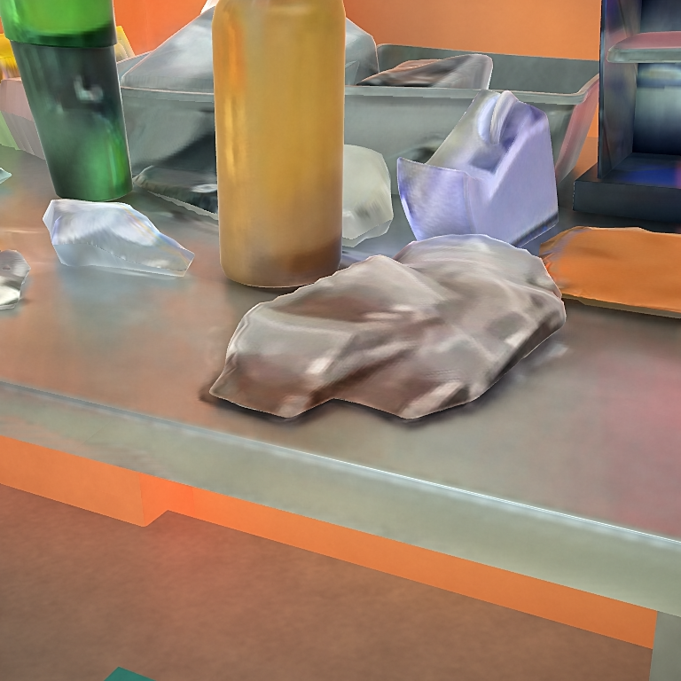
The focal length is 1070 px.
<question>Is pixel (84, 431) more in the foreground than the purple tape dispenser at pixel (482, 178)?</question>
<answer>Yes</answer>
<question>How far off is the bottle at pixel (259, 69) from whoever took this picture in cm? Leave out the unit.</question>
<answer>68.1</answer>
<question>Next: depth of pixel (47, 152) minus depth of pixel (548, 568). [cm] Leave out the unit.</question>
<answer>45.3</answer>
<question>Pixel (114, 334) is how far from the camera in cm? Leave out the unit.</question>
<answer>68.0</answer>
<question>Please compute the straight-line distance between the bottle at pixel (259, 69) and the purple tape dispenser at pixel (482, 178). [cm] Leave out the unit.</question>
<answer>18.4</answer>
